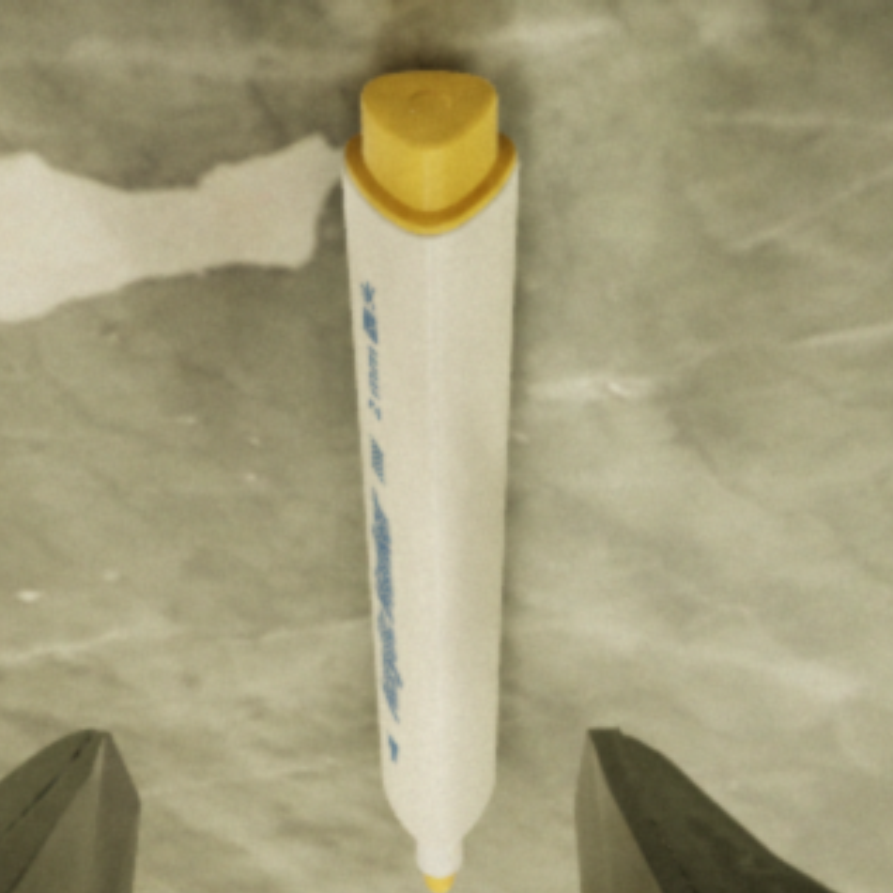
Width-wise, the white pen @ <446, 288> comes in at 1.3 centimeters.
